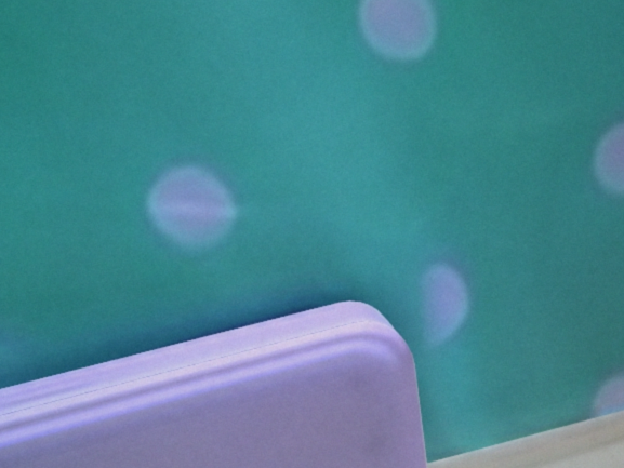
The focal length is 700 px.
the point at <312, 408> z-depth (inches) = 8.2
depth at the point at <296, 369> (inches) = 8.0
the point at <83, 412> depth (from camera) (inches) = 7.6
